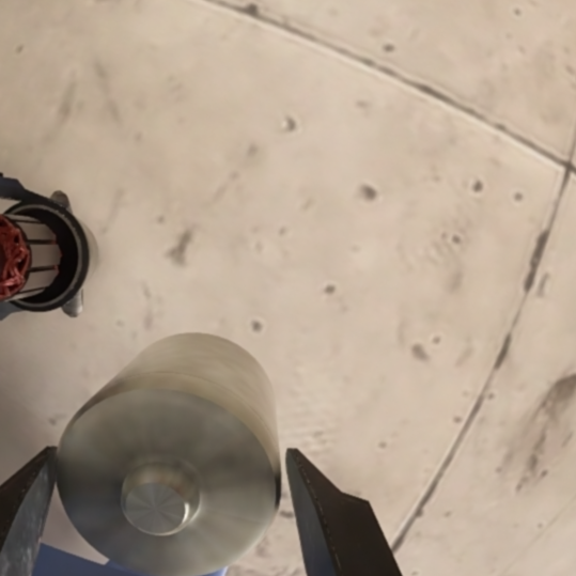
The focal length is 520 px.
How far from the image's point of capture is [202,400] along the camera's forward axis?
0.384 ft

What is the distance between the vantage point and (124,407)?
0.379ft

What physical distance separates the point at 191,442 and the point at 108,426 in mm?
20

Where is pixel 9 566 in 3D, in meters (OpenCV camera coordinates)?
(-0.052, 0.060, 0.084)

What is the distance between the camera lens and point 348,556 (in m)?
0.094

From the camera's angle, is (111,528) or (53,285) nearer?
(111,528)

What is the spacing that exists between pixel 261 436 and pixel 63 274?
0.178m

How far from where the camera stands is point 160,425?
116mm

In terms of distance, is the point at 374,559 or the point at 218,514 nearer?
the point at 374,559

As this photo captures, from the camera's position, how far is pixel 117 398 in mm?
116

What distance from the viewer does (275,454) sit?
0.122 m

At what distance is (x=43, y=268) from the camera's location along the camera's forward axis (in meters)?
0.220

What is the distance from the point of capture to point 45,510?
0.113 meters

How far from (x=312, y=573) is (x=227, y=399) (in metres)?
0.046

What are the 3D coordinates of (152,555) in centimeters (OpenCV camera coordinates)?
(-3.1, 7.1, 11.9)

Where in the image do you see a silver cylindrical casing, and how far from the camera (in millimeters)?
[183,502], 110 millimeters

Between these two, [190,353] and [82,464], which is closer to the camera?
[82,464]

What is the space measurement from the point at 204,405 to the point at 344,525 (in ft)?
0.138
